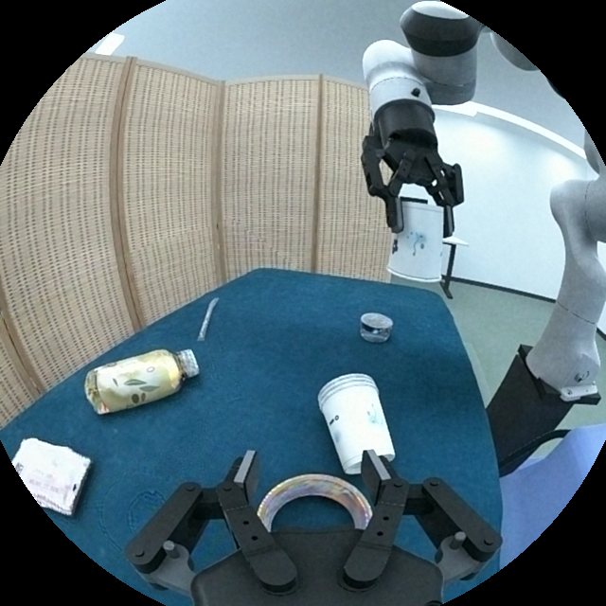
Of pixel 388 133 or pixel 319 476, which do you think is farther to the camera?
pixel 388 133

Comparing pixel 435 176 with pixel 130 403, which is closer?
pixel 435 176

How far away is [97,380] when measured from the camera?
0.218 metres

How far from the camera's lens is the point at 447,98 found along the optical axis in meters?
0.188

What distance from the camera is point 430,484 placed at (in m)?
0.076

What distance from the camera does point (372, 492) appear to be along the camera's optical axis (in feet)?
0.310

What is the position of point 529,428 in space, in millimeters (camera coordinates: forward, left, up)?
(252, -469, -260)

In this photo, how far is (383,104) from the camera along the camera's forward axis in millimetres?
197

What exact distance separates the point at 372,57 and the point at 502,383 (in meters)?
0.701

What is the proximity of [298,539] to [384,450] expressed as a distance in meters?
0.150

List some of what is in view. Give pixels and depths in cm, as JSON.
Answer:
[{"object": "white paper cup", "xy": [349, 416], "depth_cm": 20.7}, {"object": "yellow tape roll", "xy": [347, 494], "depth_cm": 14.8}, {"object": "yellow drink bottle", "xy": [120, 382], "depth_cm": 23.2}]

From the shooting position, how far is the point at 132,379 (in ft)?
0.795

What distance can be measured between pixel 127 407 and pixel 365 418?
12.63 inches

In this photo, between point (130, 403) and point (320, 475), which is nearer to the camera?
point (320, 475)

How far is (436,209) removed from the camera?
20.3 centimetres

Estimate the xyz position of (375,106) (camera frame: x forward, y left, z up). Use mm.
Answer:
(211, -95, 257)

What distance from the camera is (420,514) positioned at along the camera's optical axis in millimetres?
70

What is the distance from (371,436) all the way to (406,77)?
42.6cm
